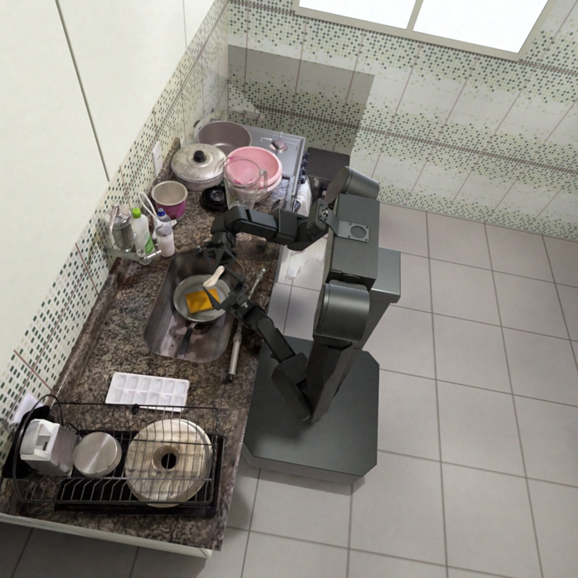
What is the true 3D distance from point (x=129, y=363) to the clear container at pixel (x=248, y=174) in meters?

0.79

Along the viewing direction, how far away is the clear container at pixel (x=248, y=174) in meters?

1.59

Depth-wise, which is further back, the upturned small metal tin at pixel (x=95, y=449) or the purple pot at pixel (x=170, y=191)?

purple pot

